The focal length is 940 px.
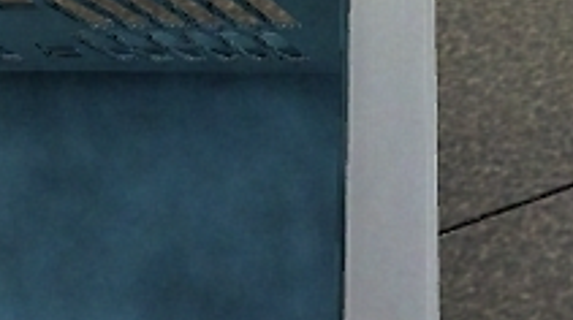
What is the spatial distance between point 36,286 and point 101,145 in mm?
39

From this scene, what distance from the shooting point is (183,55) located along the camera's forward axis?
250 mm

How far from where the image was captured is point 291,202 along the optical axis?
0.817 ft

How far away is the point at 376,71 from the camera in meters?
0.103

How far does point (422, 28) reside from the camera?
0.340 ft

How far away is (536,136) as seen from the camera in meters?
0.329

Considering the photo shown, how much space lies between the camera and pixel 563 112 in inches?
12.99

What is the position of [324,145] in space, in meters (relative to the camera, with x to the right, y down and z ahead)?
(0.010, -0.004, 0.252)

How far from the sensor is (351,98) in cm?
10.3

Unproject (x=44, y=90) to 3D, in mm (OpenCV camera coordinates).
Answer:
(-65, -19, 263)

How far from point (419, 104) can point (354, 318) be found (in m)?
0.024

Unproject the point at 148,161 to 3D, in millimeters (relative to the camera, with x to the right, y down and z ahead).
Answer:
(-36, 0, 256)

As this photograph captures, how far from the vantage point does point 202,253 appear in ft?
0.815

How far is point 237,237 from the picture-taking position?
0.248m
